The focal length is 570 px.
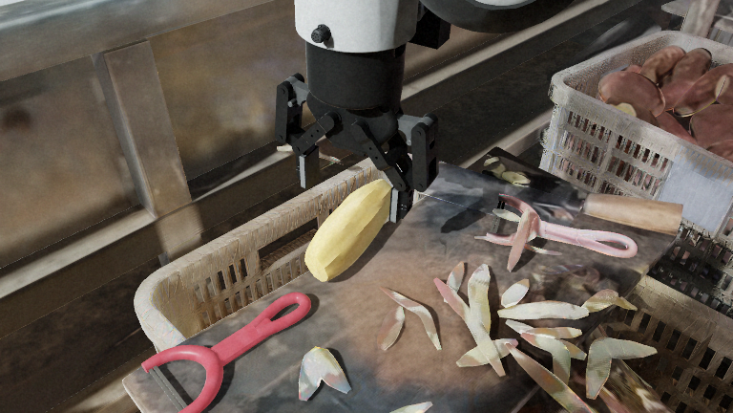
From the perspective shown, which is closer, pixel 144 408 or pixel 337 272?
pixel 144 408

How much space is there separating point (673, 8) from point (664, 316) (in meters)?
0.80

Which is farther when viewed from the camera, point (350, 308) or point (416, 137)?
point (350, 308)

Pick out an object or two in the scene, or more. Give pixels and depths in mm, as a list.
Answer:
- sweet potato (658,66): 914 mm
- cleaver (562,213): 579 mm
- red handheld peeler (216,358): 438 mm

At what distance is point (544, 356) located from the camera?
0.44m

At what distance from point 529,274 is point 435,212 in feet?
0.39

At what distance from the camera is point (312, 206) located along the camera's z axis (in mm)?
639

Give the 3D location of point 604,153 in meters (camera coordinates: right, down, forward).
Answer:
(0.345, -0.077, 0.831)

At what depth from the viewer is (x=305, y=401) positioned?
1.373ft

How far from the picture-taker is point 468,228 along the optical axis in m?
0.57

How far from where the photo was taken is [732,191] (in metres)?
0.71

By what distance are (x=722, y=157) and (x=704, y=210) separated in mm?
74

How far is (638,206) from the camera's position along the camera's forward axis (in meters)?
0.55

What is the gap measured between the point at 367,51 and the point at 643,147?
1.819 ft

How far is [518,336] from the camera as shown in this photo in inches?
18.13

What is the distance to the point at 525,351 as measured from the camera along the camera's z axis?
44.8 centimetres

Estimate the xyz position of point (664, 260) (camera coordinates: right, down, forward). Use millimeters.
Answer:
(431, 78, 829)

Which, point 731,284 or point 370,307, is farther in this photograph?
point 731,284
